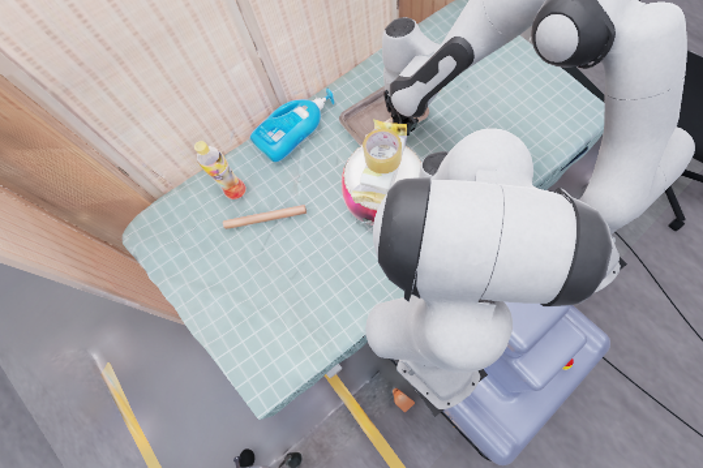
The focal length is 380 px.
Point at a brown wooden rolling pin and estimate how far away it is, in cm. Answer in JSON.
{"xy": [245, 219], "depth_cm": 110.0}
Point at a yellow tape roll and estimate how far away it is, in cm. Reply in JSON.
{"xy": [369, 138], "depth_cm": 93.5}
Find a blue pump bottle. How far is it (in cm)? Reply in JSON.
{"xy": [281, 127], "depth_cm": 114.9}
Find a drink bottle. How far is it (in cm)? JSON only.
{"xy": [236, 189], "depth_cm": 111.4}
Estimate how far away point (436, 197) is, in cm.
32.5
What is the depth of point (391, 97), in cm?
87.8
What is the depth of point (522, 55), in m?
1.29
